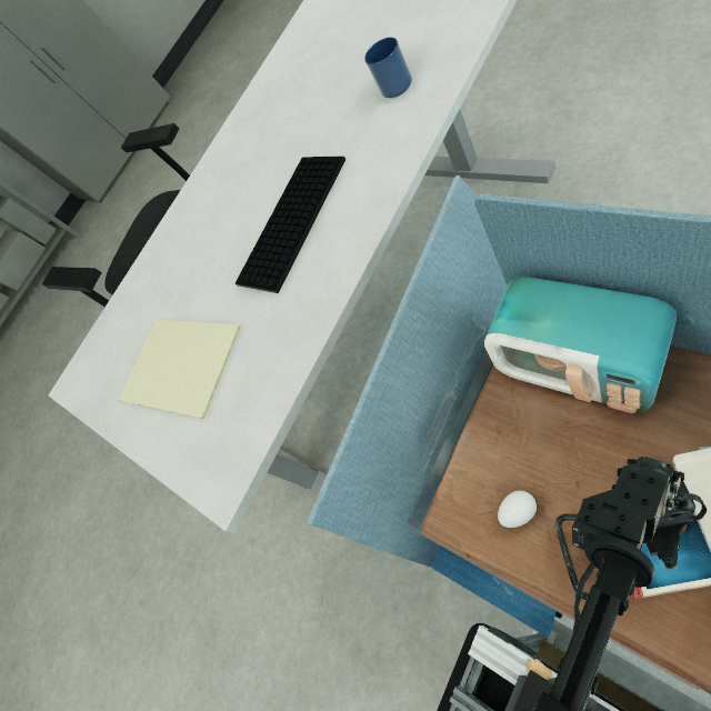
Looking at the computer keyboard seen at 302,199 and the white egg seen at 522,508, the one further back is the computer keyboard.
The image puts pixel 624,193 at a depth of one thousand five hundred seventy-five millimetres.
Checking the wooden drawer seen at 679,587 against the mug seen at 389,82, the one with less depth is the wooden drawer.
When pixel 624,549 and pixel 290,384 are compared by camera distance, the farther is pixel 290,384.
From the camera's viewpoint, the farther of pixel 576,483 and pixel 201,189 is pixel 201,189.
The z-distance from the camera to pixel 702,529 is five hundred twenty-five millimetres.
